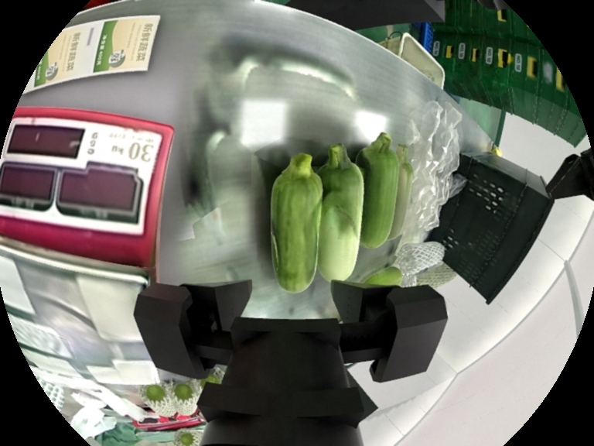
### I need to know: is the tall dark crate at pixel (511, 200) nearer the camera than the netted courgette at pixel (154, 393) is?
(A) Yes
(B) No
B

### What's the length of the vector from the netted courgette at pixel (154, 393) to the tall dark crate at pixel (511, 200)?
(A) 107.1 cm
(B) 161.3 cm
A

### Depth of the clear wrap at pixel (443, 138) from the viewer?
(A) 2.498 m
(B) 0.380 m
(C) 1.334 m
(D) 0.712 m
B

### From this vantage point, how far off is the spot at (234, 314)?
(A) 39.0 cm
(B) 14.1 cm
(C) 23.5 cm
B

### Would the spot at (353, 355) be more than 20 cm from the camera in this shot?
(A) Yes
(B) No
B

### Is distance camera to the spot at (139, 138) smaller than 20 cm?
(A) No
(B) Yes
B

